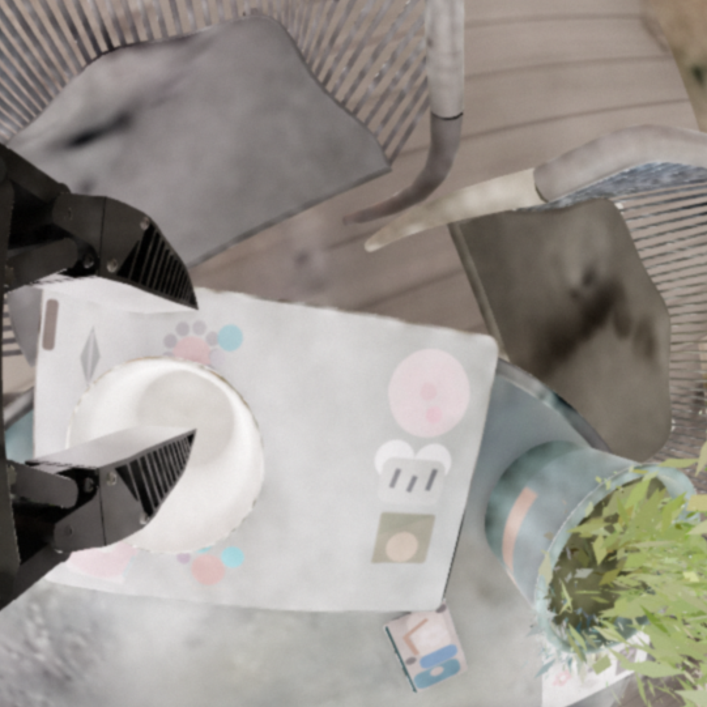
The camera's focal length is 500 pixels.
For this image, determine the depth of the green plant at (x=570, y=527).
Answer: 26.0 centimetres
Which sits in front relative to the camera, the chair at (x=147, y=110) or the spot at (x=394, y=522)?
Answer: the spot at (x=394, y=522)
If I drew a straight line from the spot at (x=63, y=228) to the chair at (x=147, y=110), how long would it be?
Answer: 56.7 centimetres
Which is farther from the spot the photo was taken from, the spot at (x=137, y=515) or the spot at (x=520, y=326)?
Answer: the spot at (x=520, y=326)
